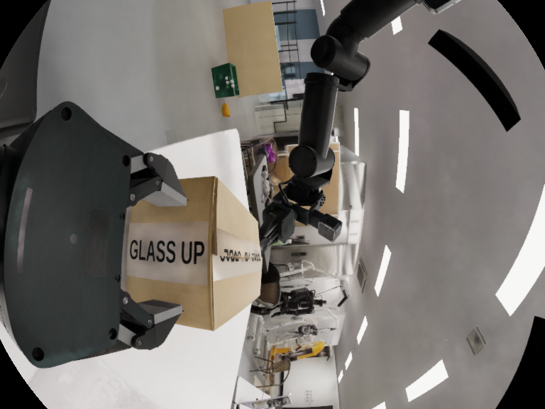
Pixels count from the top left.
How far do I need to slide sideways to line up with the point at (315, 212)?
152 millimeters right
Does the point at (210, 337) lie closer than 150 millimeters to the tips of the claw? Write 1 for yes and 0 for no.
0
Which direction, up or down in its own view, must the hand go to point right at the point at (315, 212)?
up
Check whether the point at (195, 361) sits less than 100 millimeters away from the jaw tips. Write 1 for yes and 0 for no.
0
